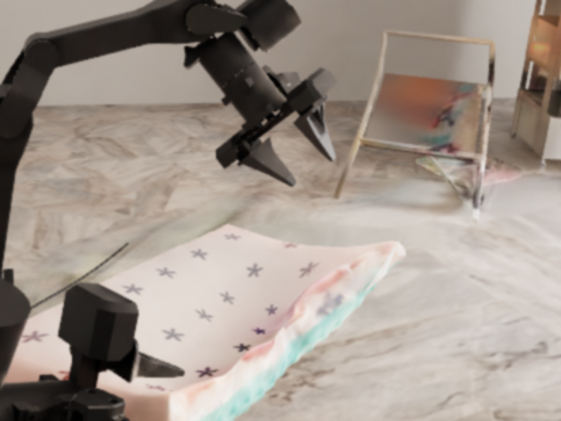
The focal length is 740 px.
Along the camera's viewing axis, point (269, 393) is 151 centimeters out.
Measured from the camera, point (404, 262) is 208 centimeters away.
Of point (34, 236) and point (179, 416), nearest the camera position is point (179, 416).
Between point (23, 359) and point (76, 292), the lens is nearest to point (76, 292).
